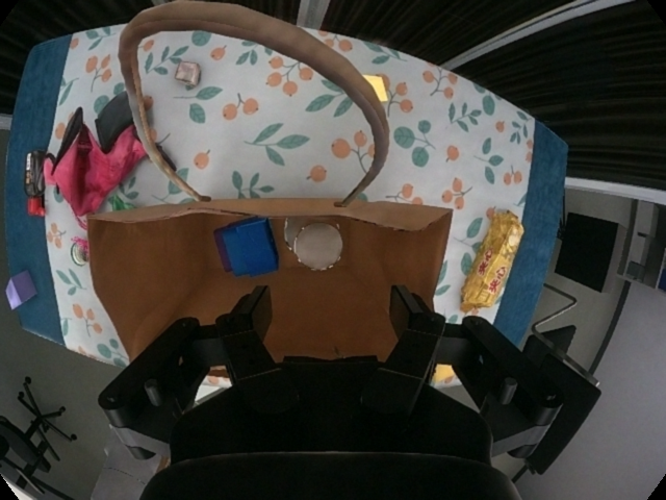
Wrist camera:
1. Is the blue toy block at (254, 244) more remote from the camera than the gold snack package at (488, 259)?
no
2. How much distance lies between the spot at pixel (254, 140) and the purple block at (24, 290), point to point (m)? Roughly is fine.
0.53 m
3. Estimate how far from the lens the small shiny block at (190, 69) is. In m, please. Roughly is fine.
0.29 m
4. Give an estimate of the distance between the small shiny block at (190, 69) and the gold snack package at (488, 259). In m, please. Roughly is fine.
0.54 m
5. For this photo, is the spot at pixel (259, 24) or the purple block at (24, 290) closer to the camera?
the spot at pixel (259, 24)
6. Estimate how far from the lens the spot at pixel (194, 481) is. In m, please. Roughly is fine.
0.02 m
